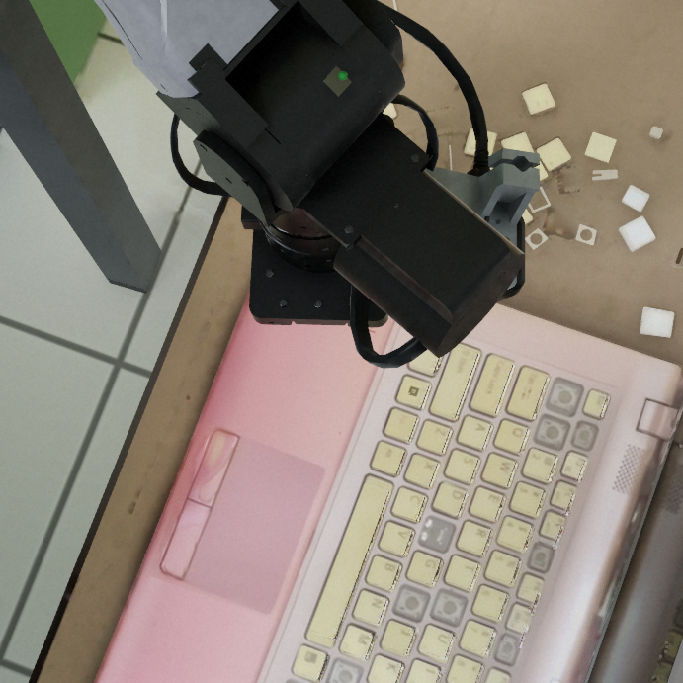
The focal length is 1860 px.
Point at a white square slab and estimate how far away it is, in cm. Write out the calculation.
Pixel: (660, 319)
Edges: (641, 320), (672, 325)
Size in the image = √((672 - 641)² + (325 - 320)²) = 31 px
True size ≈ 1.7 cm
Depth = focal length × true size / size in the image = 1860 × 1.7 / 31 = 102.0 cm
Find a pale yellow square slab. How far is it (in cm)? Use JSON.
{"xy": [597, 150], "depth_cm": 103.8}
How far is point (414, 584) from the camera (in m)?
0.97
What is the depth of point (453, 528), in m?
0.98
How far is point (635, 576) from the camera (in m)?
0.91
